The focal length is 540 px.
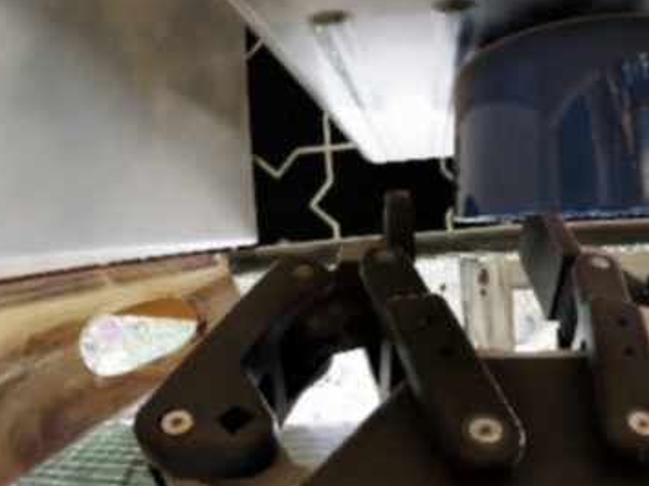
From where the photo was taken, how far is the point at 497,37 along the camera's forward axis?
13.6cm

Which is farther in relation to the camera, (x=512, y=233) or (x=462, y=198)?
(x=512, y=233)

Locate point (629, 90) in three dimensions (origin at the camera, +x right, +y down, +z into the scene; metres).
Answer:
(0.065, -0.035, 0.102)

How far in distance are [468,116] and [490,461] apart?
0.098 m

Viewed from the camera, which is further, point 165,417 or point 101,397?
point 101,397

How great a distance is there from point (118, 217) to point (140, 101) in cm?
6.3

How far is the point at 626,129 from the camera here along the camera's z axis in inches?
4.04

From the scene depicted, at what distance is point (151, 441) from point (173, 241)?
8.26 inches

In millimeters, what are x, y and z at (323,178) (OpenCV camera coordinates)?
(-1, -63, 527)

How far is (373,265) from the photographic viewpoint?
119 mm

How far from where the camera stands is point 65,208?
182mm

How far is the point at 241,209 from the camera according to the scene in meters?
0.414

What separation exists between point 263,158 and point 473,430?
0.488 meters

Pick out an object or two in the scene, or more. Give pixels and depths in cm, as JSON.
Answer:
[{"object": "blue round container", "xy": [563, 101], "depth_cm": 11.1}]

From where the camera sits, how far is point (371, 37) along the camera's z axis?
13.5 cm

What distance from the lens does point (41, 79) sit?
6.63 inches

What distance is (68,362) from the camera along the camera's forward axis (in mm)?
215

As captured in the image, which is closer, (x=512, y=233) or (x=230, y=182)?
(x=230, y=182)
